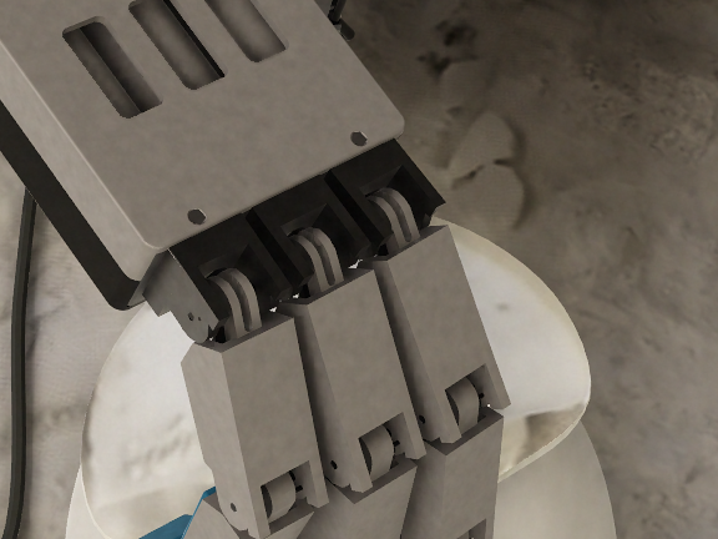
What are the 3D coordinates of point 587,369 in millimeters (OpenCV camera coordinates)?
(81, 36, 763)

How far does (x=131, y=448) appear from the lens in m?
0.738

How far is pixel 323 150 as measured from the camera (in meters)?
0.636

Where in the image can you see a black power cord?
(21, 288)

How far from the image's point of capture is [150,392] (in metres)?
0.750

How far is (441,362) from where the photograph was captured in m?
0.647

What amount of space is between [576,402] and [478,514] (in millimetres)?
84

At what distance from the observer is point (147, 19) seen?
64.3 centimetres

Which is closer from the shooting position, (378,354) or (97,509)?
(378,354)

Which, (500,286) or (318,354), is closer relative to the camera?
(318,354)

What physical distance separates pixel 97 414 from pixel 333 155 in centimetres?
16.0

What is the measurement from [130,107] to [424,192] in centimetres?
9.1

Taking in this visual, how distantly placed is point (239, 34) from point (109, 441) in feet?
0.536

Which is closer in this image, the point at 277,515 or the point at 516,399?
the point at 277,515

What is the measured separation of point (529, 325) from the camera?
0.770 m

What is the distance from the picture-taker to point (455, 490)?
2.195 ft

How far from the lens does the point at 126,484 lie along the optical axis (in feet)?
2.395

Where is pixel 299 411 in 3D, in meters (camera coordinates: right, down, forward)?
(-0.017, 0.041, 0.624)
